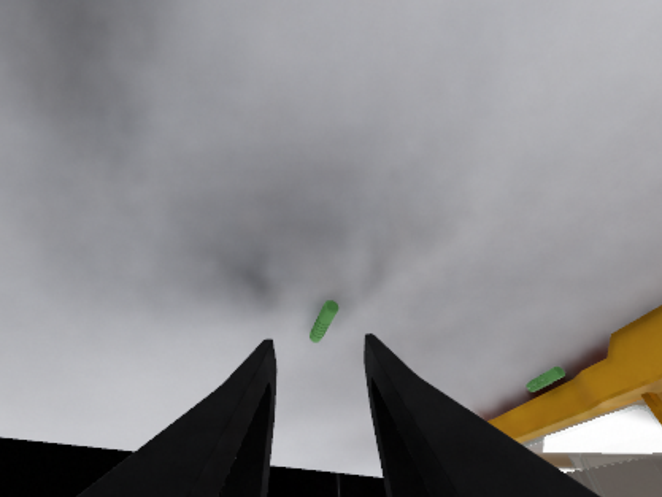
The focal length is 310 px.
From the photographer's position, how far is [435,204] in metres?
0.090

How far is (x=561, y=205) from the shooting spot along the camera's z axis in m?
0.093

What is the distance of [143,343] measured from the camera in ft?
0.438

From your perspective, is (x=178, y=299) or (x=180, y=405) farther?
(x=180, y=405)

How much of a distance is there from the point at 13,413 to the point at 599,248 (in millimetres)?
333

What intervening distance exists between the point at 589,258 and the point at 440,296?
0.048 meters

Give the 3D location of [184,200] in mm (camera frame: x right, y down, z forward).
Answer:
(-40, -12, 83)

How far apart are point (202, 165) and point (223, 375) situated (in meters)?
0.127

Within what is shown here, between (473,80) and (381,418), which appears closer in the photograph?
(473,80)

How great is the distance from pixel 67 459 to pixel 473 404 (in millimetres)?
1319

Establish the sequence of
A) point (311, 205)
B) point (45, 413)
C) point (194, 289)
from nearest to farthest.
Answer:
point (311, 205), point (194, 289), point (45, 413)

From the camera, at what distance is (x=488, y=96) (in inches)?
2.80

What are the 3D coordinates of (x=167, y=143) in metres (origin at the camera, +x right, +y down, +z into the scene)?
(-0.038, -0.023, 0.072)

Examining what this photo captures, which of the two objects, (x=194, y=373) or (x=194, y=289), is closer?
(x=194, y=289)

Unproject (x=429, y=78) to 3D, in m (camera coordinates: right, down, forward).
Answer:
(0.019, -0.033, 0.068)

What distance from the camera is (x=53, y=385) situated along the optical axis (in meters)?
0.160

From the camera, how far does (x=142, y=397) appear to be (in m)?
0.179

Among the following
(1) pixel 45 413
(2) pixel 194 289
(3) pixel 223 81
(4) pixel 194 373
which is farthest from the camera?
(1) pixel 45 413

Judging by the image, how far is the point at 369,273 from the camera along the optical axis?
0.109 m

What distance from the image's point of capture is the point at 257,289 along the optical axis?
111mm

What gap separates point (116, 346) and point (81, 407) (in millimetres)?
102

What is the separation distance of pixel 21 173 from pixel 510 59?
0.112 metres

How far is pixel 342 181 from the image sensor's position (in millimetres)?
83
